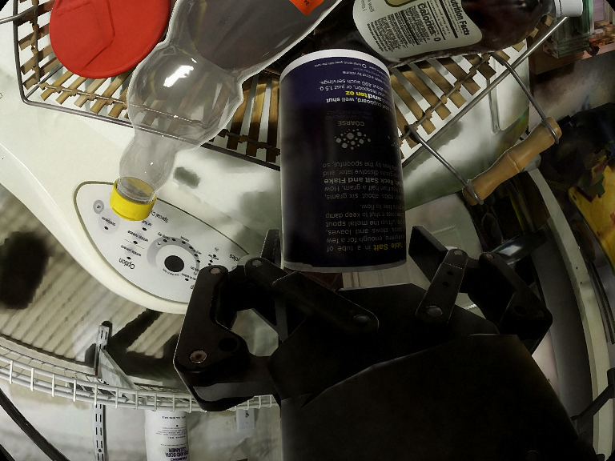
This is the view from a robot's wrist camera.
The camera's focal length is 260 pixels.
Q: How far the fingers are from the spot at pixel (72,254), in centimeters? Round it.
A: It's 38 cm.
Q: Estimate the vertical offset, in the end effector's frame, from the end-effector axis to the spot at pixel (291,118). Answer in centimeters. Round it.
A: Shift 7 cm up.
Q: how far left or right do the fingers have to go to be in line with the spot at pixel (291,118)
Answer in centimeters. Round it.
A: Close to 3 cm left.
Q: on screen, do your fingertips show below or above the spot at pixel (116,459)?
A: The fingertips appear above the spot at pixel (116,459) in the picture.
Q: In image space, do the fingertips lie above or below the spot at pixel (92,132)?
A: The fingertips appear below the spot at pixel (92,132) in the image.
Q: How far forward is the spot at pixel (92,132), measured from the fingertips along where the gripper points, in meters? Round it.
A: 0.12 m from the fingertips.
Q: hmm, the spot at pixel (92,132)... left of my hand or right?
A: Left, no doubt.
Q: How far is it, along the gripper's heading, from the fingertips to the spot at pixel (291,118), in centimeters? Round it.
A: 1 cm more.
